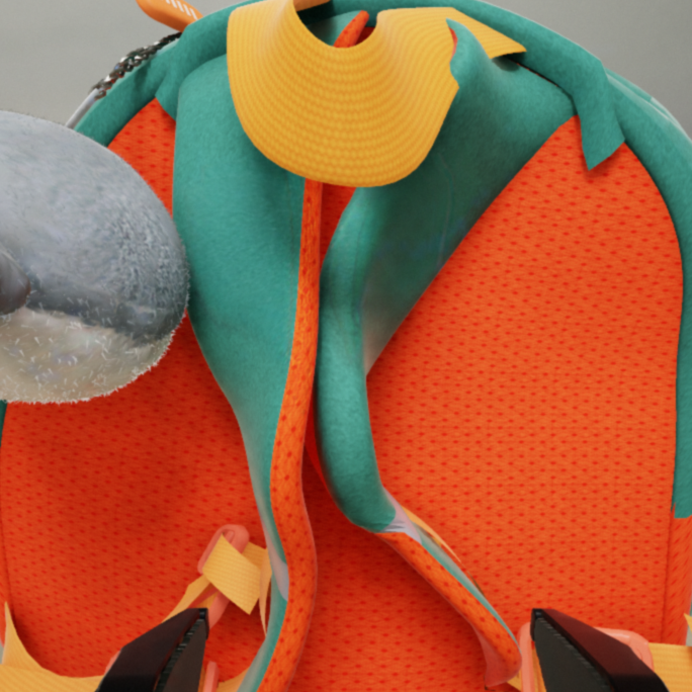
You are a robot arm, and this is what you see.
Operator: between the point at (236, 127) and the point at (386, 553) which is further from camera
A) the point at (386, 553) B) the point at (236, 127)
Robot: A
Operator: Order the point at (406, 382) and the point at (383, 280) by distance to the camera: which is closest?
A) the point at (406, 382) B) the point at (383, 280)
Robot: B
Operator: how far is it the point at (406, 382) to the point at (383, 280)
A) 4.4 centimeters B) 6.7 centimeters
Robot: A
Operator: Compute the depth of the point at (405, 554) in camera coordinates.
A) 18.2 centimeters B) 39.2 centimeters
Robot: A
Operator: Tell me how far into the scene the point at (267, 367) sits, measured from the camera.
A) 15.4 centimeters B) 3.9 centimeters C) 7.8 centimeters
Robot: A
